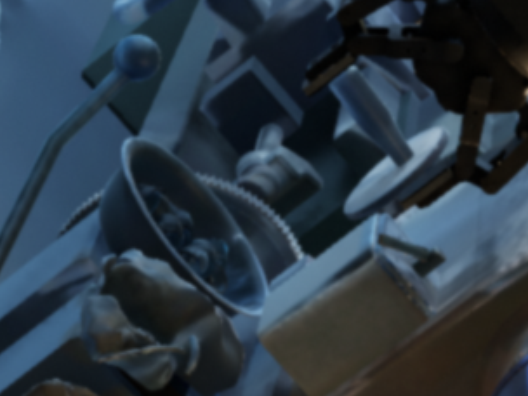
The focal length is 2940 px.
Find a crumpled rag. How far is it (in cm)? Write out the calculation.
Pixel: (138, 292)
Edges: (137, 381), (189, 284)
Apparent size = √((189 − 137)² + (381 − 284)²) = 110 px
Physical size ≈ 9.8 cm
Depth = focal length × physical size ÷ apparent size = 2940 × 9.8 ÷ 110 = 261.9 cm
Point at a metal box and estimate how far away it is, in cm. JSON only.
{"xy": [384, 289], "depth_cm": 240.9}
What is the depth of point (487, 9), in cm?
173.2
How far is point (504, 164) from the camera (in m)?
1.781
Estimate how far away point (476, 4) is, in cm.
173.6
